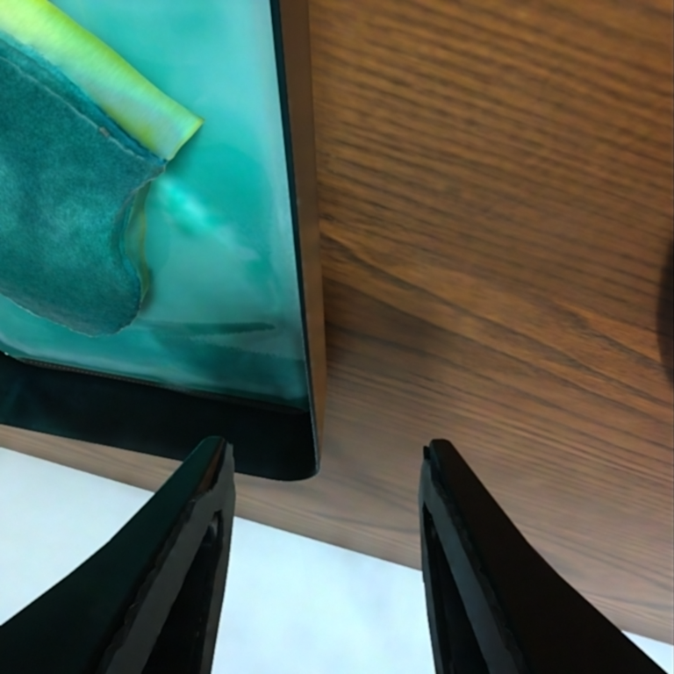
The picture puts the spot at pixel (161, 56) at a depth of 5.4 inches.
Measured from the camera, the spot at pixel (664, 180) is 5.8 inches away.
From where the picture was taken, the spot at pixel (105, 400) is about 10.9 inches away.
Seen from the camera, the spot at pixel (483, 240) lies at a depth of 7.0 inches.
